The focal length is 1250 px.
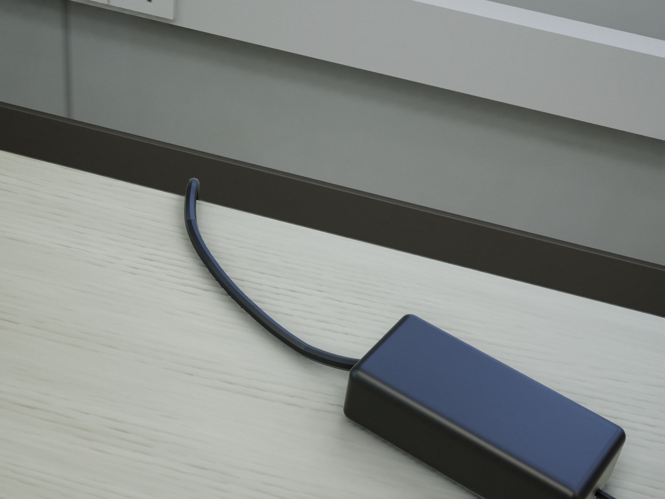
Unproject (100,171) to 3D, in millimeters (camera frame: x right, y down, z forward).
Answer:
(-339, -114, 1827)

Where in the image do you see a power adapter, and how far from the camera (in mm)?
(446, 428), 508 mm

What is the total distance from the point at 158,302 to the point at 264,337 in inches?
2.10

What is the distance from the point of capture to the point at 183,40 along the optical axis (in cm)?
166.2

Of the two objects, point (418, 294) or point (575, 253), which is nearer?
point (418, 294)

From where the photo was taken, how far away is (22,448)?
1.680 feet

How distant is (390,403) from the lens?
1.701 feet

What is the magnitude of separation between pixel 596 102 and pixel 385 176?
0.328 metres

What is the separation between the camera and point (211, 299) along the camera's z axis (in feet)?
1.939

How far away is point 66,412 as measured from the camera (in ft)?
1.735

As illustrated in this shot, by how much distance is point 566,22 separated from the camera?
4.909 ft

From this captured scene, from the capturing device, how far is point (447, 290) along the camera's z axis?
614mm

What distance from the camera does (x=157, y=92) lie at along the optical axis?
1725mm

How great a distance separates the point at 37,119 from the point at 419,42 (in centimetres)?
59.8

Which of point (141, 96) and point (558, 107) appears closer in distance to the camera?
point (558, 107)

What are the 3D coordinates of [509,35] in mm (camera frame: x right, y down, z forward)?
(211, -255, 1491)

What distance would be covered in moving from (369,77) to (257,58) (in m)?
0.152

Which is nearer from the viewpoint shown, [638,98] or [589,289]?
[638,98]
